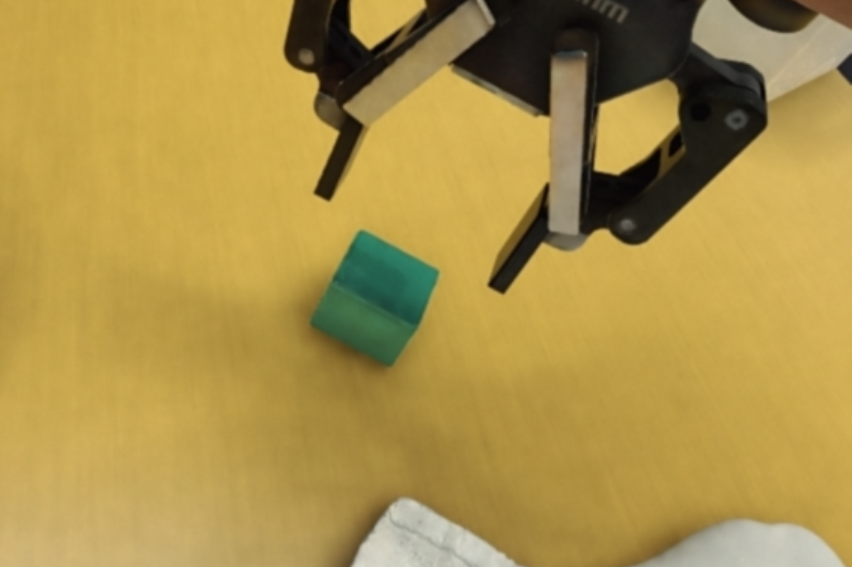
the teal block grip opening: 3.8 cm
